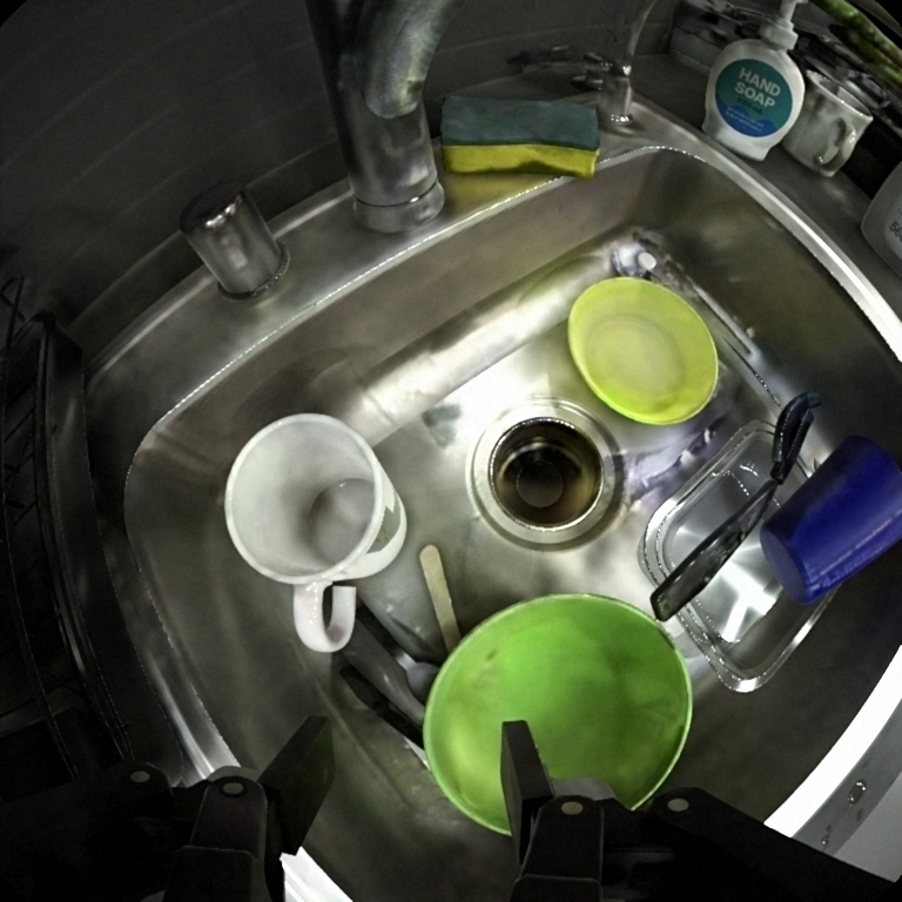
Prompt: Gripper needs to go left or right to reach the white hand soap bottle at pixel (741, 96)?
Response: right

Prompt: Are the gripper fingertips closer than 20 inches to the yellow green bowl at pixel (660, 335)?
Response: Yep.

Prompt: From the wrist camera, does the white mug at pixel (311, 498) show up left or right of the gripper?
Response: left

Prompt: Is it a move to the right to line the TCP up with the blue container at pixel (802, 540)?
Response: Yep.

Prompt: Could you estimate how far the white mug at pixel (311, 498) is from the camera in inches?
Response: 11.7

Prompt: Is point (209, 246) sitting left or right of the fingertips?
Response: left

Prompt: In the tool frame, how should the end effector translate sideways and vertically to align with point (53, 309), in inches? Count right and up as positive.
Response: -11.9, 8.2

